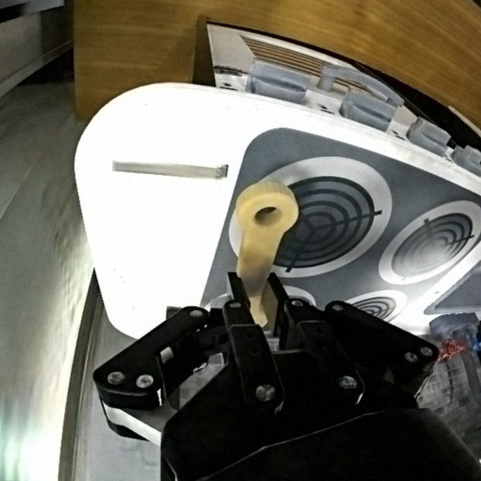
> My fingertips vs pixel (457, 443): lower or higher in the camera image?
Higher
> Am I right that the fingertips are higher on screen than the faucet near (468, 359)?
Yes
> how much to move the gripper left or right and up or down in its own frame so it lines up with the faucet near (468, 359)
Right 37.7 cm and down 17.2 cm
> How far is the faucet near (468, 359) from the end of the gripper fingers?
About 41.9 cm
